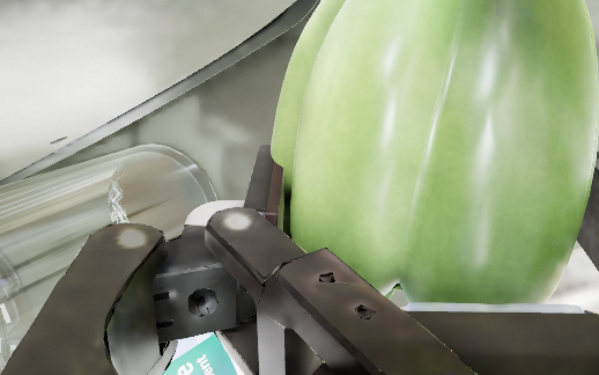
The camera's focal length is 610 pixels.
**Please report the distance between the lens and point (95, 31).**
approximately 15.3 cm

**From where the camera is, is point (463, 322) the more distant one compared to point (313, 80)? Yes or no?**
no

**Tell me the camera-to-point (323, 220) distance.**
approximately 12.1 cm

